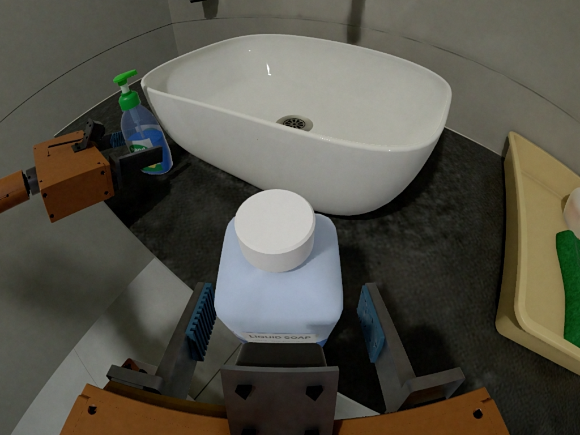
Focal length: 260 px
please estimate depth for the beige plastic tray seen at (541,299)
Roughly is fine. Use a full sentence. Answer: The distance from the camera to the beige plastic tray seen at (541,299) is 9 in.
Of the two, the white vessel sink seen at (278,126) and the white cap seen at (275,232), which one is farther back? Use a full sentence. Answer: Looking at the white vessel sink seen at (278,126) and the white cap seen at (275,232), the one further back is the white vessel sink.
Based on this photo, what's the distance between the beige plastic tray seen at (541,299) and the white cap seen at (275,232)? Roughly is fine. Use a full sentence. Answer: The distance of the beige plastic tray seen at (541,299) from the white cap seen at (275,232) is about 15 in.
